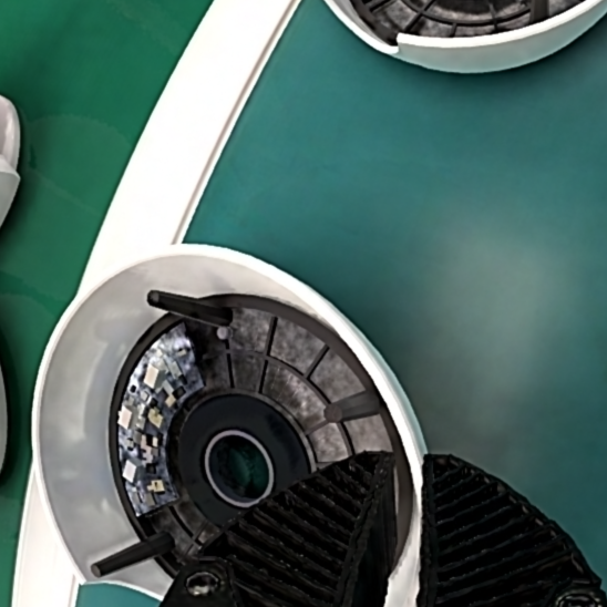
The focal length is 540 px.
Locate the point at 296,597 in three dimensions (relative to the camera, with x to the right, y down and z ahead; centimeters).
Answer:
(-0.4, 4.3, 7.3)

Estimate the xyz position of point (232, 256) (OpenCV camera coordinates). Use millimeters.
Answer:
(-17, -10, 126)

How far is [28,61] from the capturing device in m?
0.265

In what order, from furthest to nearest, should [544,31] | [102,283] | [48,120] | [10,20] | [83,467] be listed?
[10,20] > [48,120] > [83,467] > [102,283] > [544,31]

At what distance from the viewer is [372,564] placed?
88 millimetres

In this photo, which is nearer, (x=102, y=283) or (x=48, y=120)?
(x=102, y=283)

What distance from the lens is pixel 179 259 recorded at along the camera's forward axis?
5.47 inches

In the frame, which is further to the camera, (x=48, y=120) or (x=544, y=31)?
(x=48, y=120)

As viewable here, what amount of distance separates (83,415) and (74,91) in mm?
161

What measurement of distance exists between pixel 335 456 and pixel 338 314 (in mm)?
48

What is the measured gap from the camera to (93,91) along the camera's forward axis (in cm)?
23.6

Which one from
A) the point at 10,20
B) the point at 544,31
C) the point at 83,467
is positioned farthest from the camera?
the point at 10,20

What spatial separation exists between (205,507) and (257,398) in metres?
0.040

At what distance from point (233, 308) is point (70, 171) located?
5.18 inches

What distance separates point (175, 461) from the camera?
166 mm

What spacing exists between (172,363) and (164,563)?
6.6 cm

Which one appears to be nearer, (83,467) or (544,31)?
(544,31)

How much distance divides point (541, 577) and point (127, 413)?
0.415ft

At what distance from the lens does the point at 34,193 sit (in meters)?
0.246

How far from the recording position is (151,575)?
0.521ft

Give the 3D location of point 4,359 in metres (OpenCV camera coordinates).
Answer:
(-0.151, 0.036, 0.247)

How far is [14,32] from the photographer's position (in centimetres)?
27.6

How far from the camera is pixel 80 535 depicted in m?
0.154
